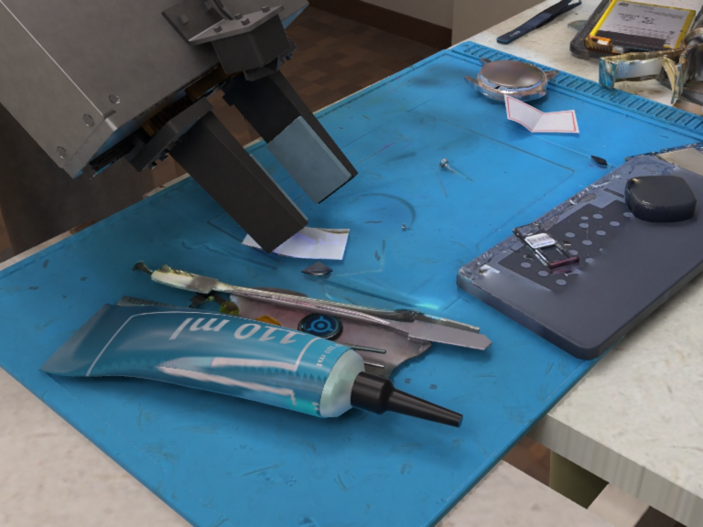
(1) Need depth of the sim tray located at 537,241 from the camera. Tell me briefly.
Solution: That's 17.3 in.
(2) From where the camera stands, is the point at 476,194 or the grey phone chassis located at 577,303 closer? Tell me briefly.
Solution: The grey phone chassis located at 577,303, it seems.
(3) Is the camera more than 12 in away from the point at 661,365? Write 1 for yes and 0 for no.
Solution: 1
